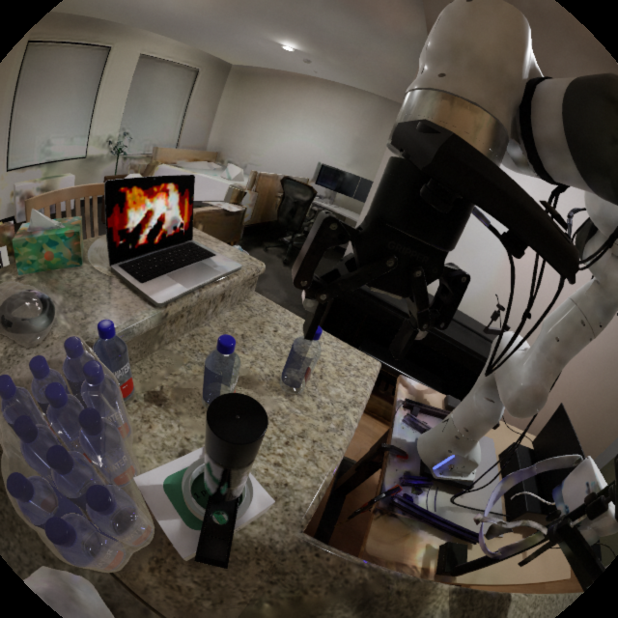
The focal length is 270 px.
<question>The clear tape roll at (193, 468) — depth?</question>
<answer>0.306 meters</answer>
<question>What's the extra depth of the wooden chair at (76, 191) beyond the loose water bottle at (217, 379)?</question>
<answer>0.317 meters</answer>
<question>i need the depth for the spot at pixel (328, 453)</question>
<answer>0.501 meters</answer>
<question>what depth is the silver laptop at (146, 214) at</question>
<answer>0.609 meters</answer>
<question>Depth-wise, the spot at pixel (249, 378) or the spot at pixel (453, 210): which comes first?</question>
<answer>the spot at pixel (453, 210)</answer>
<question>In terms of depth, which comes first from the camera: the spot at pixel (380, 403) or the spot at pixel (269, 309)?</question>
<answer>the spot at pixel (269, 309)</answer>
<question>Which of the spot at pixel (186, 458) and the spot at pixel (496, 101) is the camera farther from?</question>
<answer>the spot at pixel (186, 458)</answer>
<question>Work out how far the loose water bottle at (217, 379) is from the clear tape roll at (193, 468).</question>
<answer>0.164 meters</answer>
